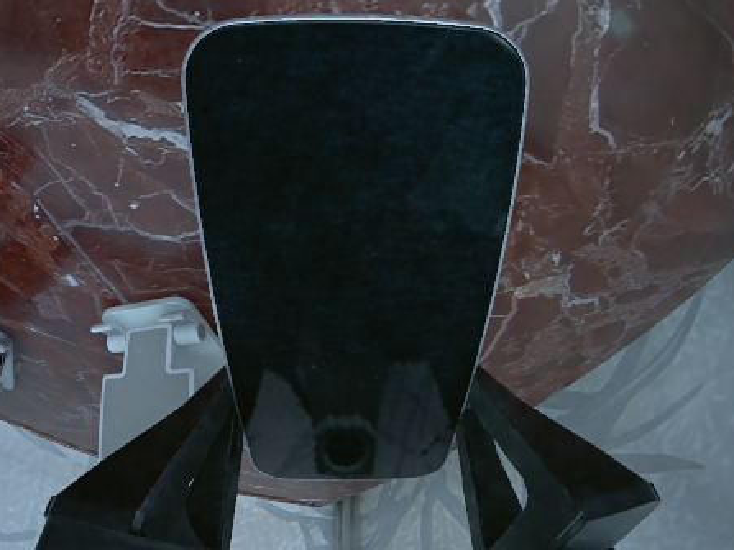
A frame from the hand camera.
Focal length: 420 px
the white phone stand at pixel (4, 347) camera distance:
21.5 centimeters
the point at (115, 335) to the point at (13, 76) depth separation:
10.4 centimeters
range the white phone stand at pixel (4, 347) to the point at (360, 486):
42.0 centimeters
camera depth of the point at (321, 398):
11.8 centimeters
